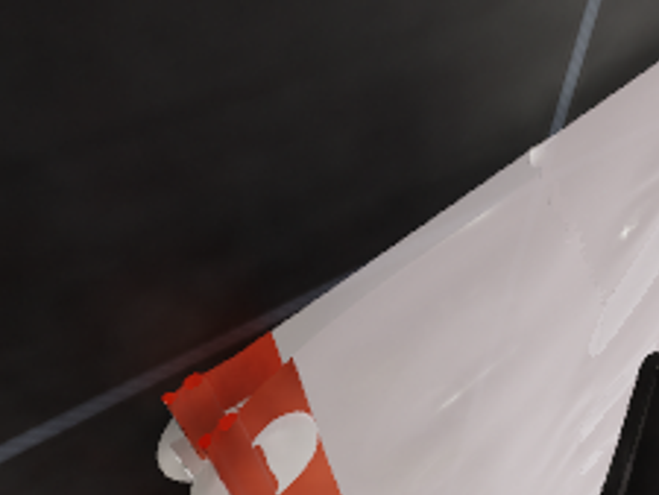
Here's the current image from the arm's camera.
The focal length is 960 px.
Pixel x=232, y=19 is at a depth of 3.2 in.
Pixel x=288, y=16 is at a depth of 3.4 in.
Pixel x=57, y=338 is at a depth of 3.7 in.
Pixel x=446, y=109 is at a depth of 4.2 in.
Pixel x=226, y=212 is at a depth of 3.8 in.
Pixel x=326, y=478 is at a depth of 5.1 in.
